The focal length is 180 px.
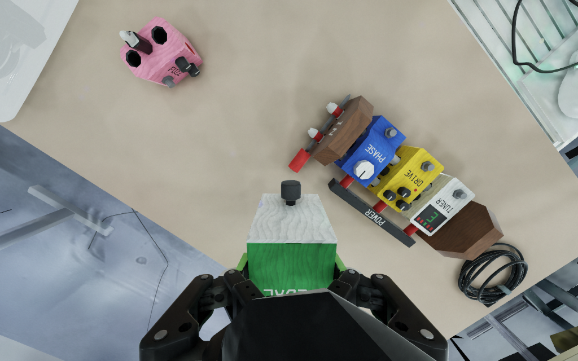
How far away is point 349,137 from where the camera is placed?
229 mm

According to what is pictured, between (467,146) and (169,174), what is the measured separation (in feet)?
1.772

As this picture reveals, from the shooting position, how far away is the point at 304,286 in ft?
0.523

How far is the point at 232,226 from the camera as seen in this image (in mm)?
368

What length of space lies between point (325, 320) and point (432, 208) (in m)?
0.358

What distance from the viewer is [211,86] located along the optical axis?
0.292 m

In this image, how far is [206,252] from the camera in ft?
1.267

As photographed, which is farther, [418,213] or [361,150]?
[418,213]

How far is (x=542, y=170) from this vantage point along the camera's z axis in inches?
13.22

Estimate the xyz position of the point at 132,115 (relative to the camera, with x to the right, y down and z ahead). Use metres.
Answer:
(-0.263, -0.109, 0.305)

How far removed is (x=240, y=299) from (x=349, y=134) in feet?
0.669

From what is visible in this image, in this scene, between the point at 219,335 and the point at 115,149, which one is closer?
the point at 219,335

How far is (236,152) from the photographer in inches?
12.74

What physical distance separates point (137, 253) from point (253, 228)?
178.1 cm

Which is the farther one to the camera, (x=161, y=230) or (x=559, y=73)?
(x=161, y=230)

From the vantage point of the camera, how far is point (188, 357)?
0.272 ft

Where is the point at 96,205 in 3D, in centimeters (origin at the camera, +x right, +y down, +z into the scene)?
(-136.9, 17.8, 128.9)

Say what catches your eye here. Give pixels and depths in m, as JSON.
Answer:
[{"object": "power bar", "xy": [386, 225], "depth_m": 0.308}, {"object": "blue pedal", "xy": [376, 158], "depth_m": 0.274}, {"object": "pink pedal", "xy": [161, 58], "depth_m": 0.234}, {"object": "yellow pedal", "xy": [399, 190], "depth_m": 0.282}]
